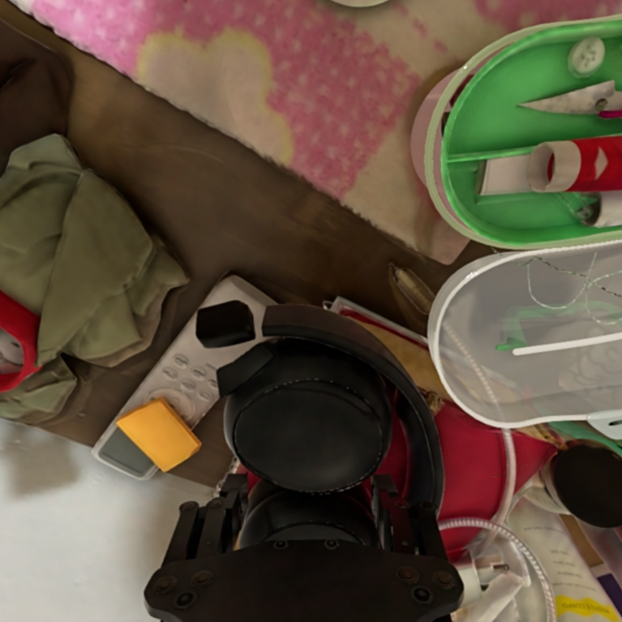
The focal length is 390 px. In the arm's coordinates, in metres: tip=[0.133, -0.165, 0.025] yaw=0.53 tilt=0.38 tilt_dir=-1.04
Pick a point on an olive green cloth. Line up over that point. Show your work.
Olive green cloth: pixel (94, 286)
Spot straight below the gripper: (310, 456)
Error right in the image ~ -0.111 m
Error up in the image ~ 0.080 m
Image right, in the arm's axes = (cos(yaw), sin(yaw)) = (cos(0.53), sin(0.53)) = (0.863, 0.506)
Image up, in the arm's axes = (-sin(yaw), cos(yaw)) = (-0.506, 0.863)
Move = error right * image right + error up * image up = -0.111 * (0.863, 0.506) + 0.080 * (-0.506, 0.863) = (-0.136, 0.013) m
Target = tip + move = (0.133, -0.165) + (-0.136, 0.013) = (-0.003, -0.152) m
Distance to move = sqrt((-0.136)**2 + 0.013**2) = 0.137 m
Lined up before moving (within 0.02 m)? 0.137 >= 0.02, so no
